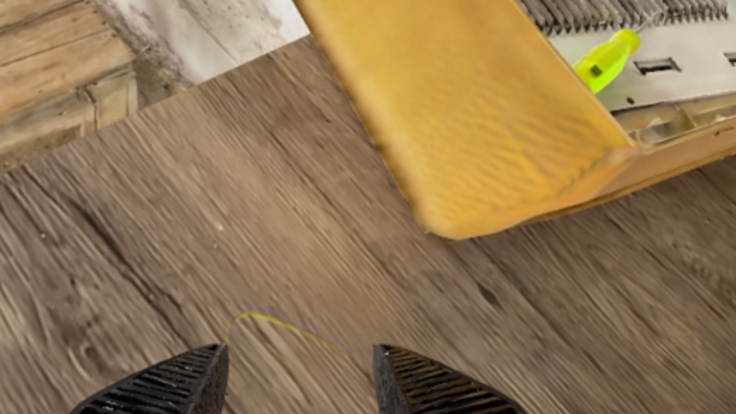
From the end effector fingertips to the neon yellow screwdriver it is 11.1 in.
Horizontally, the spot at column 109, row 216 is offset from the gripper to the left.
The gap from the gripper tips to the spot at column 165, row 229 is around 6.0 in.
Aiming the tool tip at the spot at column 725, row 366 without moving forward requires 9.2 in to the right and 3.6 in down.
Ignoring sideways offset, the spot at column 109, row 216 is ahead of the fingertips along the tool axis by 5.3 in.
The gripper's remaining advance to be level with the spot at column 725, row 366 is 5.5 in.
